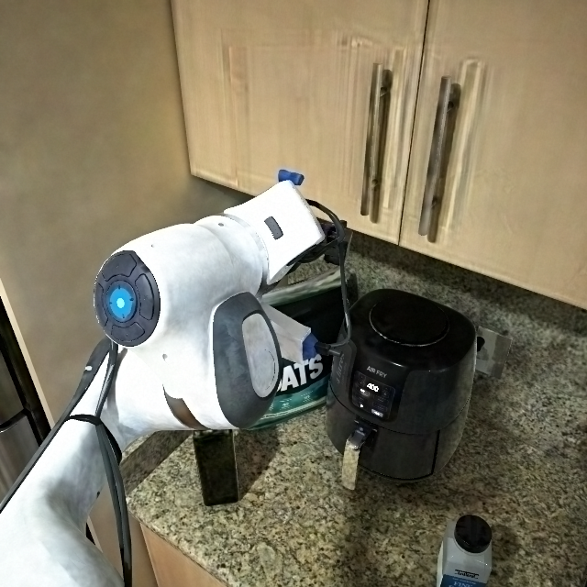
<question>Of the black air fryer @ x=419, y=380 and the surface at x=40, y=149, which has the smaller depth?</question>
<answer>the surface at x=40, y=149</answer>
<question>What's the camera depth reading for the dark green glass bottle @ x=224, y=472?</question>
<answer>approximately 111.7 centimeters</answer>
<question>Is it the surface at x=35, y=359 or the surface at x=404, y=584 that's farther from the camera?</question>
<answer>the surface at x=404, y=584</answer>
